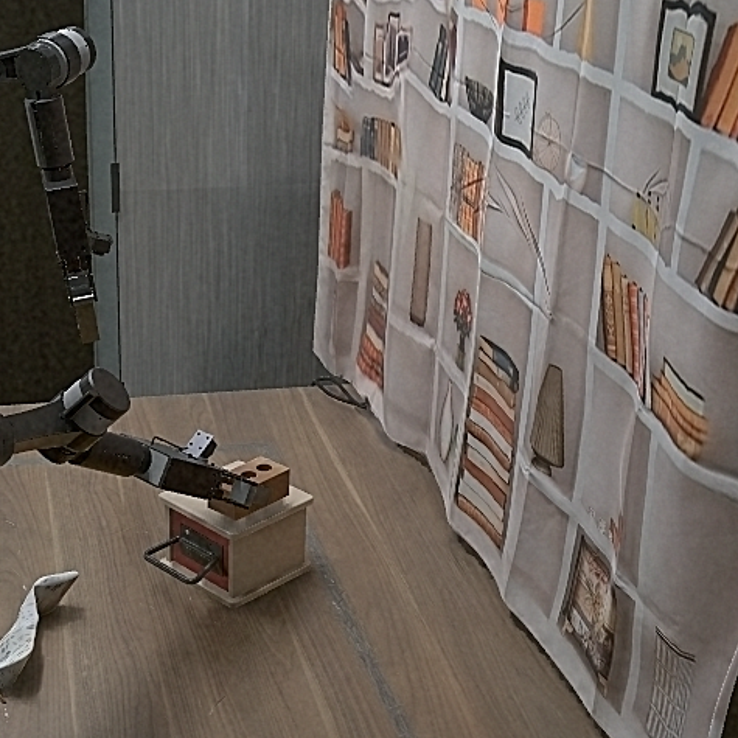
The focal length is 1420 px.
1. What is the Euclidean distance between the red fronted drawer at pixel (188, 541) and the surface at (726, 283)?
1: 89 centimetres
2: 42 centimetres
1: 89 centimetres
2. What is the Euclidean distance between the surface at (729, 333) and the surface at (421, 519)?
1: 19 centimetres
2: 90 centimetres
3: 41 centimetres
2: 90 centimetres
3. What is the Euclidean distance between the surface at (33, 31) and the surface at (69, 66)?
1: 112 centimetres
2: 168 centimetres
2: 168 centimetres
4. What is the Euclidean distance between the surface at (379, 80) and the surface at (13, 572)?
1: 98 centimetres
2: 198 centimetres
1: 98 centimetres
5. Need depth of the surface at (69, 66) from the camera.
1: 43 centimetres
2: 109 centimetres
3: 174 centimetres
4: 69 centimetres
3: 174 centimetres
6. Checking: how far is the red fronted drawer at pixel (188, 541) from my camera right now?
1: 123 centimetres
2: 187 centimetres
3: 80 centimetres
2: 187 centimetres
